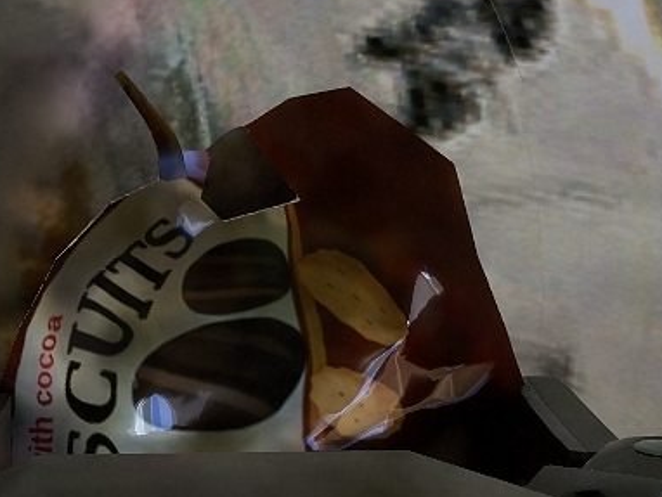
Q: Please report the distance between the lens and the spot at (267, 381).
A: Approximately 16.3 centimetres.
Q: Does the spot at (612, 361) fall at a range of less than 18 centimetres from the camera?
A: no
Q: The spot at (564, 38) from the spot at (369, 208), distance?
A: I get 12.4 centimetres.
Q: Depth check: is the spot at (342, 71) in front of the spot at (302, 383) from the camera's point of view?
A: no
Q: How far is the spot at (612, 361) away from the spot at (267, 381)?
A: I get 15.5 centimetres.
